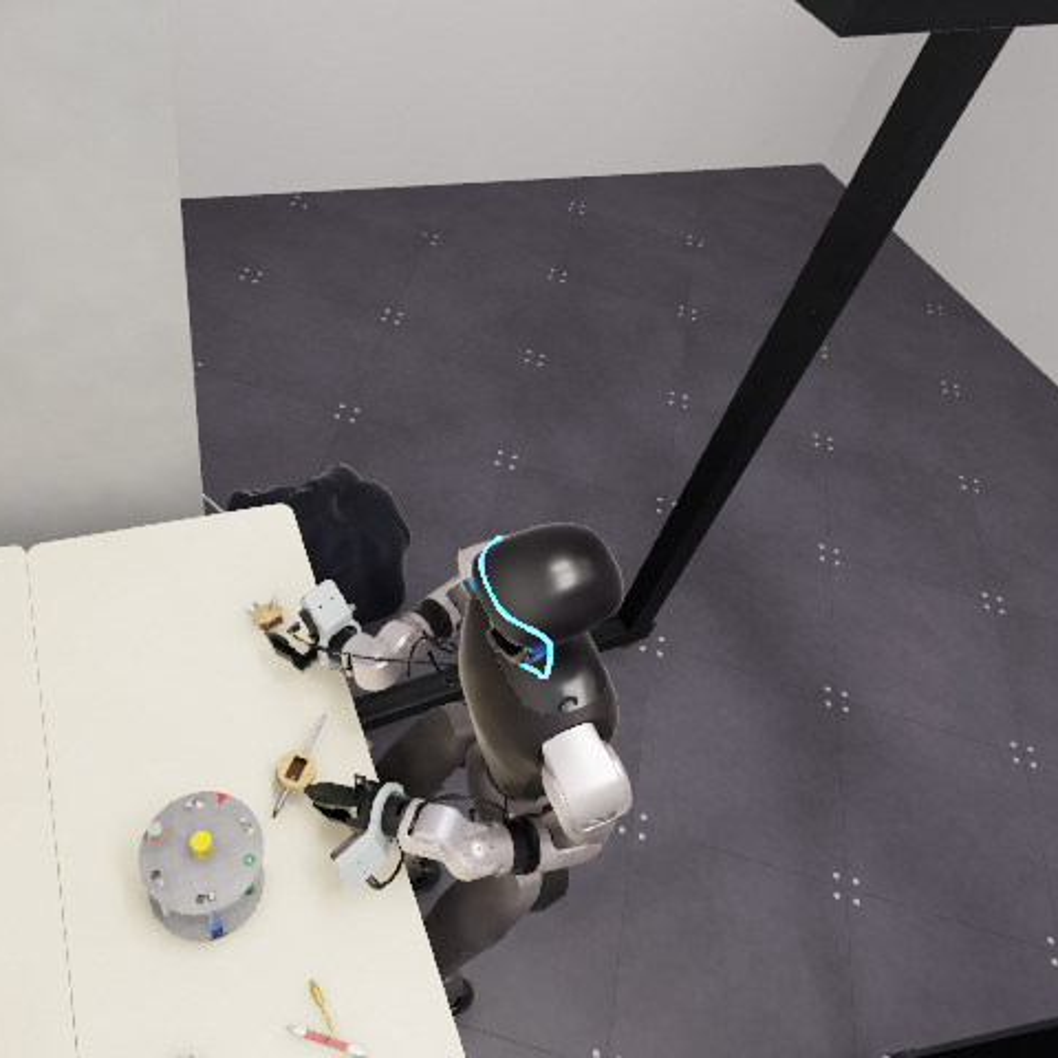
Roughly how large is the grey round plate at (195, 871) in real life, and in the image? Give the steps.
Actual span ≈ 13.4 cm
Edge pixels: (139, 853), (263, 853)
Span in the image = 263 − 139 = 124 px
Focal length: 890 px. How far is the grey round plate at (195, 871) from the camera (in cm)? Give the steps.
Depth = focal length × actual span / span in the image = 890 × 13.4 / 124 = 96.2 cm
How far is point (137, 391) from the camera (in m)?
1.268
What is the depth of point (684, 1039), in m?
1.761
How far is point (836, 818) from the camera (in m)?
2.113
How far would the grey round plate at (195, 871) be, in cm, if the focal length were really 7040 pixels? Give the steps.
Depth = focal length × actual span / span in the image = 7040 × 13.4 / 124 = 760.8 cm
